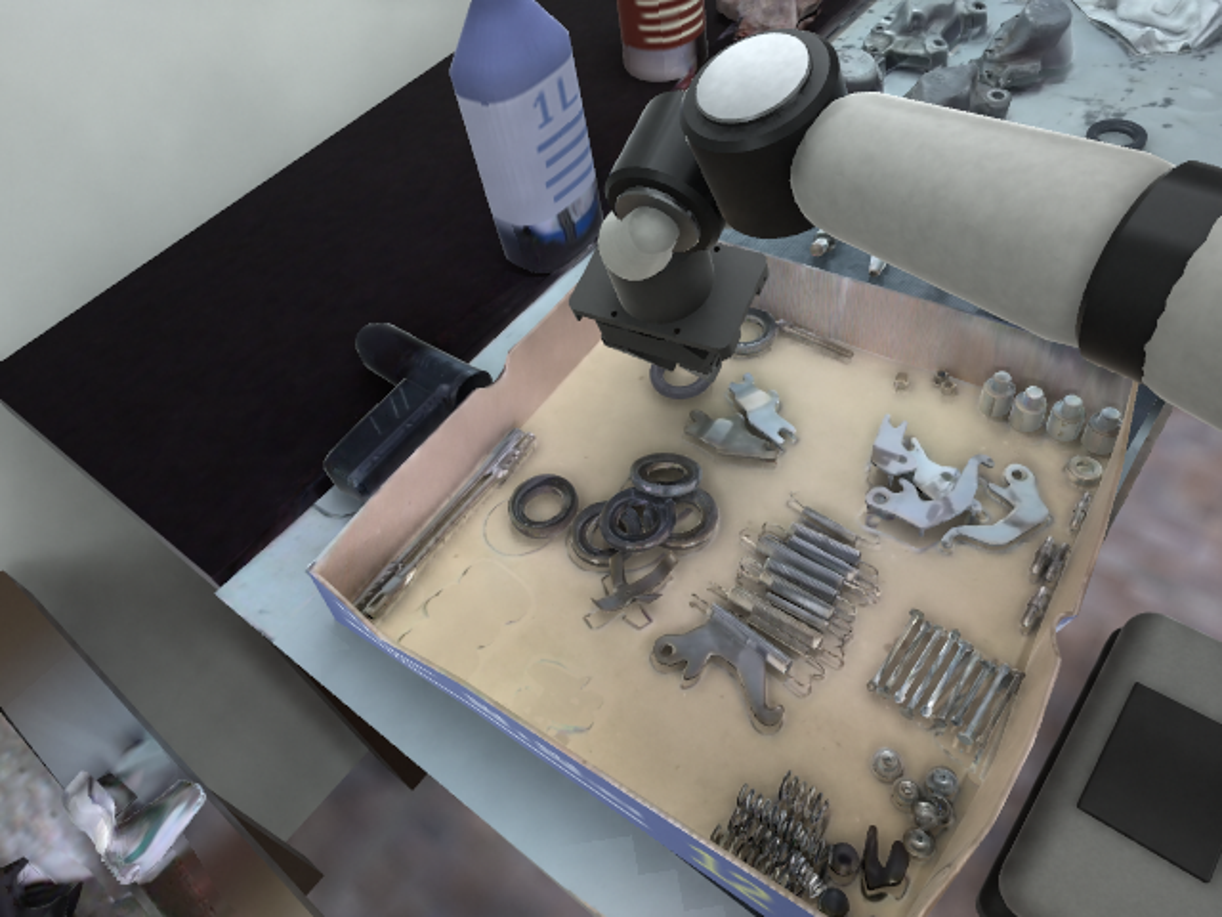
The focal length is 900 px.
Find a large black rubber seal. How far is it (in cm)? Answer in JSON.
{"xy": [558, 486], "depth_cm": 57.2}
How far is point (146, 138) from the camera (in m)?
0.793
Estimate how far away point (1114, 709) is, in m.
1.168
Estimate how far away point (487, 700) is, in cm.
43.7
